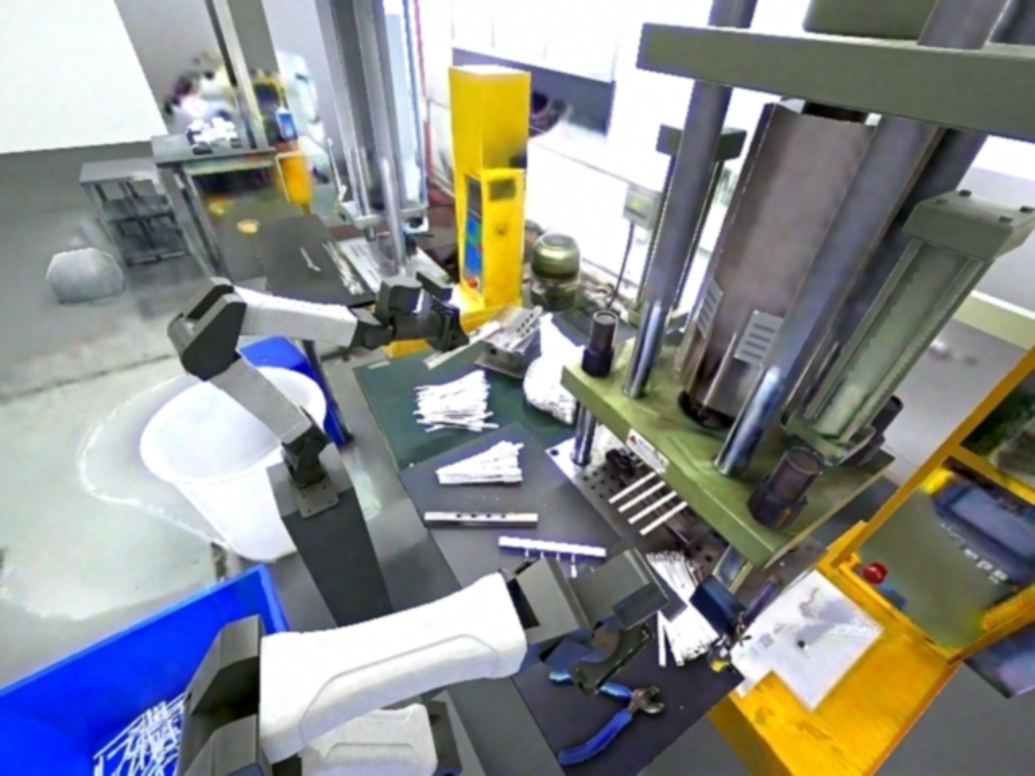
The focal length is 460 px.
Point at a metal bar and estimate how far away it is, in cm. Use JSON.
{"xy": [429, 520], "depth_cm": 85.6}
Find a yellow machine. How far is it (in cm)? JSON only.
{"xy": [485, 134], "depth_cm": 129.1}
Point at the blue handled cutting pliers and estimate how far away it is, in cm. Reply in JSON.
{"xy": [592, 747], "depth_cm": 61.0}
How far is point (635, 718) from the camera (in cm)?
64.6
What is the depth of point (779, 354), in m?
0.528
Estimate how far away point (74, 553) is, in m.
1.794
